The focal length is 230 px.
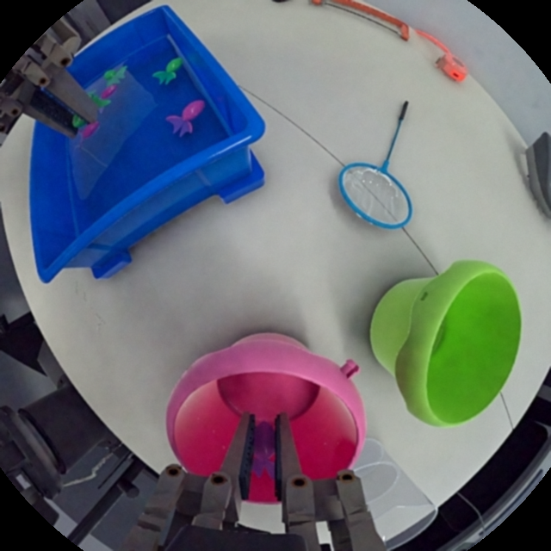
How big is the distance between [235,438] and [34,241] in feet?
0.66

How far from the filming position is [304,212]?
0.20 meters

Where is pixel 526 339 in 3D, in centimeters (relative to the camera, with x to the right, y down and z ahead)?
(39.1, 10.0, 19.5)

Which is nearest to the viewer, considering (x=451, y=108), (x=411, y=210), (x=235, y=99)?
(x=235, y=99)

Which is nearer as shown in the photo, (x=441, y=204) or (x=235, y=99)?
(x=235, y=99)

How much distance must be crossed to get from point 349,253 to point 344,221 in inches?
1.13

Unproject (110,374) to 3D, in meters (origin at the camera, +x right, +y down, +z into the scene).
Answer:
(-0.182, 0.109, 0.193)

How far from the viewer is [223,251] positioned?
0.641 ft

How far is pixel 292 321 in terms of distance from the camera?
0.20 m

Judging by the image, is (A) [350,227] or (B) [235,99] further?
(A) [350,227]

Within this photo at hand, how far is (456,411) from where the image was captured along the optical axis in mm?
110

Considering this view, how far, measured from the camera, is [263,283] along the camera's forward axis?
0.640ft

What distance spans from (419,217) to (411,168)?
0.180 ft

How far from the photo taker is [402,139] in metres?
0.20

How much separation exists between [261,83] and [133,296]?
0.874 ft

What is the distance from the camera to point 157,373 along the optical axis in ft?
0.64

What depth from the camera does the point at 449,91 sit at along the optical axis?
0.655 feet
